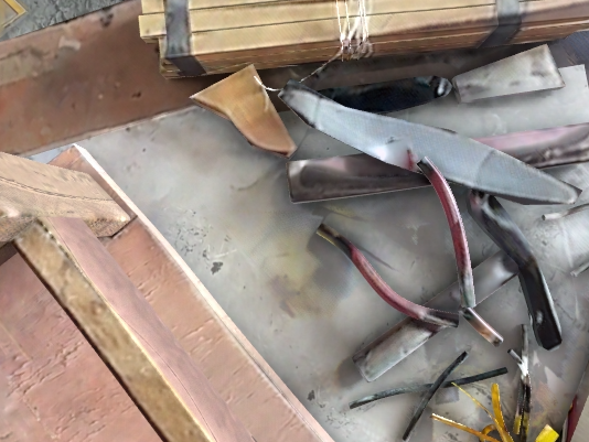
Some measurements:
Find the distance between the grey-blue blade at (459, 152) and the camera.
Roughly 32 centimetres.
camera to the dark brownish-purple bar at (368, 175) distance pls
Roughly 32 centimetres.
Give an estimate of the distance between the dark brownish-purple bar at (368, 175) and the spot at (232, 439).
Roughly 19 centimetres.
